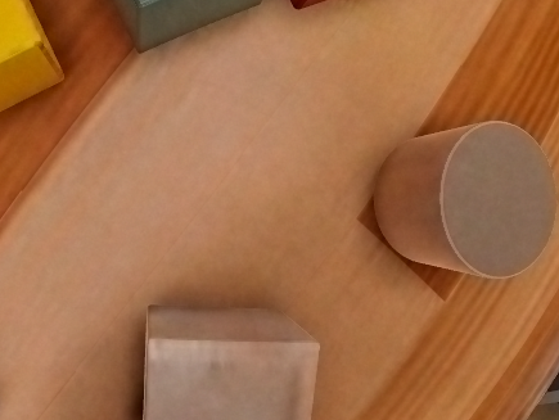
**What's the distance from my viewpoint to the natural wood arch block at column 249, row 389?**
86 mm

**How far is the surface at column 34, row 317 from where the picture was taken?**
104 mm

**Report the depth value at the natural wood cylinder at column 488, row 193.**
95 mm

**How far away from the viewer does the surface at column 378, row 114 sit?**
123 mm

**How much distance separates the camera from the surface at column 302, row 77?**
118 mm

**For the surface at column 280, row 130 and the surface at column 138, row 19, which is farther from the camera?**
the surface at column 280, row 130

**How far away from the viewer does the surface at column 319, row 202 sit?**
119 mm

